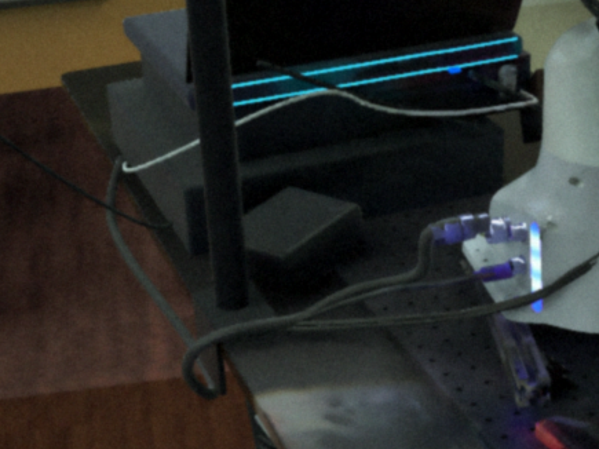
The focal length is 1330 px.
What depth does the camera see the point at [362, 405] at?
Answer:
1.10 metres
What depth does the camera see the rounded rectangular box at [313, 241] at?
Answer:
1.26 metres
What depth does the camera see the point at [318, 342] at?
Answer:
1.19 metres
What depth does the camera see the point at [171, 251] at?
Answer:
1.38 metres
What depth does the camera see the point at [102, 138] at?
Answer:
1.70 metres
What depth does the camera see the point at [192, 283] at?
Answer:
1.31 metres
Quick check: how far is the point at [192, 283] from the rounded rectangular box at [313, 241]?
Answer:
0.14 metres
